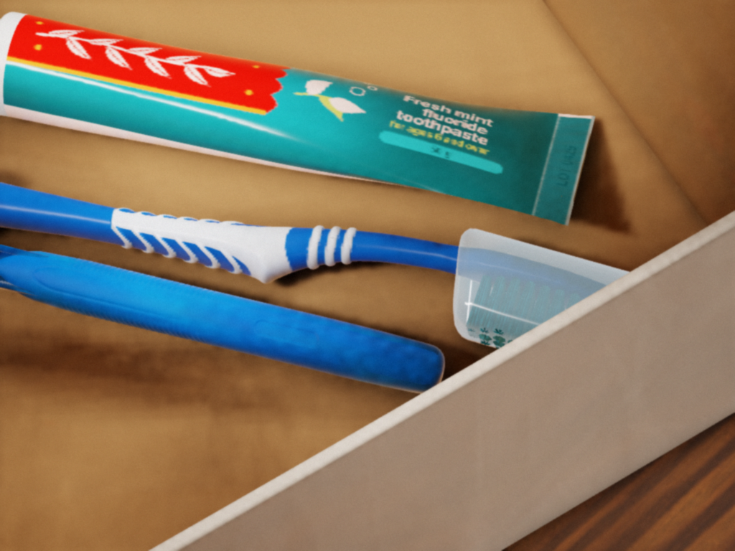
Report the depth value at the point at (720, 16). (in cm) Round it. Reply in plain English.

About 46 cm.

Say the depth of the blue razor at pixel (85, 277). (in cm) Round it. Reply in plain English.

I'd estimate 50 cm.

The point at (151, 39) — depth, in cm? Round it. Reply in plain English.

It's roughly 55 cm from the lens.

